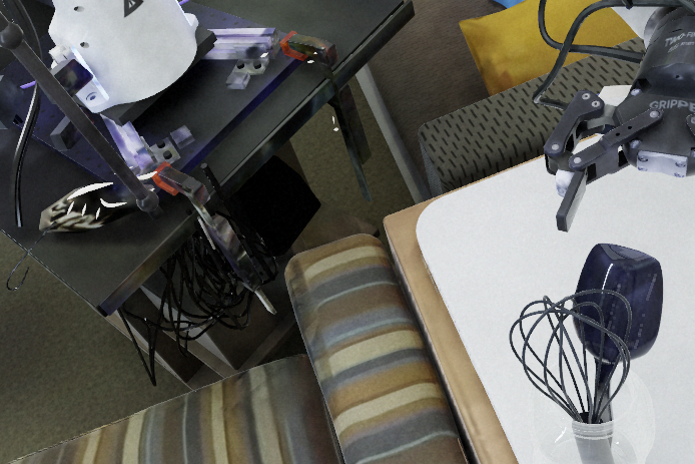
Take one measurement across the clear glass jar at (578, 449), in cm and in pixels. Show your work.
Physical span: about 8.8 cm
Edges: (532, 454), (653, 442)
Span in the image = sqrt((653 - 532)^2 + (454 - 442)^2) = 122 px
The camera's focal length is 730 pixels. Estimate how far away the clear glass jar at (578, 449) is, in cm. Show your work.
Depth = focal length * physical span / span in the image = 730 * 8.8 / 122 = 52.7 cm
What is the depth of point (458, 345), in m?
0.756
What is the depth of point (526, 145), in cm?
90.5
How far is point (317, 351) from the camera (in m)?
0.825
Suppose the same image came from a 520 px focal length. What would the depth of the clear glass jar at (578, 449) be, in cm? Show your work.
Depth = focal length * physical span / span in the image = 520 * 8.8 / 122 = 37.5 cm
